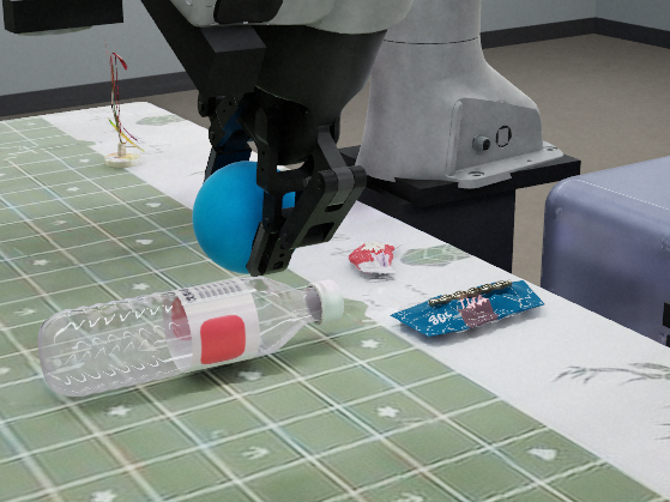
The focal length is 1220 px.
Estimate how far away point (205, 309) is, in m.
0.834
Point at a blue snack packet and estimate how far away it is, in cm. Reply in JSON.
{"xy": [500, 303], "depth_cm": 93.1}
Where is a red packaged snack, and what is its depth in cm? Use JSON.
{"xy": [382, 253], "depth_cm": 104.1}
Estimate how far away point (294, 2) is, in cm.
52.9
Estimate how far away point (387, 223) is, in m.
1.155
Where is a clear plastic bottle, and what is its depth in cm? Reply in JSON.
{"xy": [125, 344], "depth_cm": 80.6}
